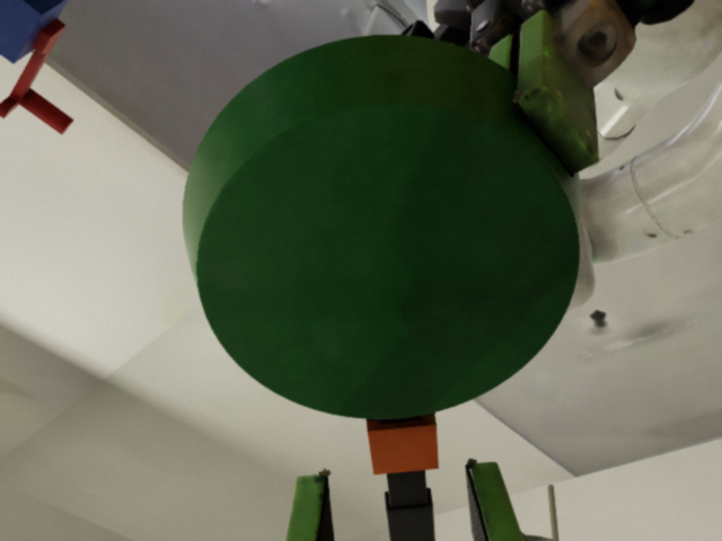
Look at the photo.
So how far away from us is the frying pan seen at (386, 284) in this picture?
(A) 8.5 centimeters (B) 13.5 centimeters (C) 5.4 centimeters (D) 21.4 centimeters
(B)
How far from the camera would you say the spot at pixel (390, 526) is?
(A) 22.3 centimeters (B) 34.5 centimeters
(A)
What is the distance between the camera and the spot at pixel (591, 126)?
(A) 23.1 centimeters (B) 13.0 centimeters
(B)
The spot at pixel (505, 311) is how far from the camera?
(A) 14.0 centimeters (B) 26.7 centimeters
(A)
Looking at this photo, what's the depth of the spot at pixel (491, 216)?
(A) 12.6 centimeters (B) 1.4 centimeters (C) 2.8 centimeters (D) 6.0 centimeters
(A)
